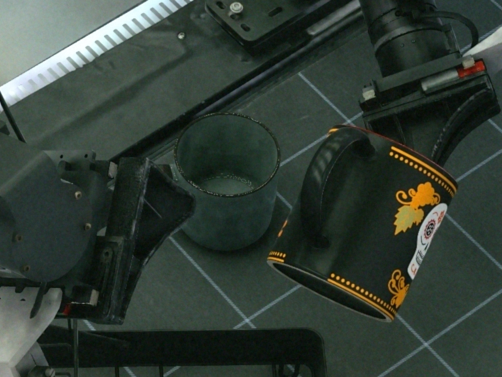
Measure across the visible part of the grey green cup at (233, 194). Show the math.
Real size ~ 11.7 cm
Endpoints: (203, 115), (252, 243)
Apparent size = sqrt((252 - 203)**2 + (243 - 115)**2) = 137 px
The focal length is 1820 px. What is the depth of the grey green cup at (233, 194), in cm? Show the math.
Distance from the camera = focal length * real size / apparent size = 1820 * 11.7 / 137 = 155.4 cm
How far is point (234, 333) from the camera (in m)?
1.448
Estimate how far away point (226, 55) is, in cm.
170.4
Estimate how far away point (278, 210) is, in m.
1.603
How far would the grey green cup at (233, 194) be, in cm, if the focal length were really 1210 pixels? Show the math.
Distance from the camera = focal length * real size / apparent size = 1210 * 11.7 / 137 = 103.3 cm
